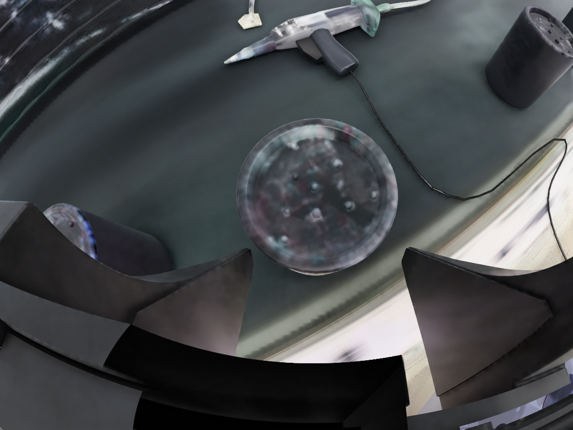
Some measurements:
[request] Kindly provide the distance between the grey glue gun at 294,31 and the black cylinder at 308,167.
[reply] approximately 18.9cm
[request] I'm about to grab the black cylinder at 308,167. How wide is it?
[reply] approximately 7.1cm
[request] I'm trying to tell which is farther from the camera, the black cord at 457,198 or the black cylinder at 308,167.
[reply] the black cord
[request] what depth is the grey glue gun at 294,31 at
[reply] approximately 25.2cm
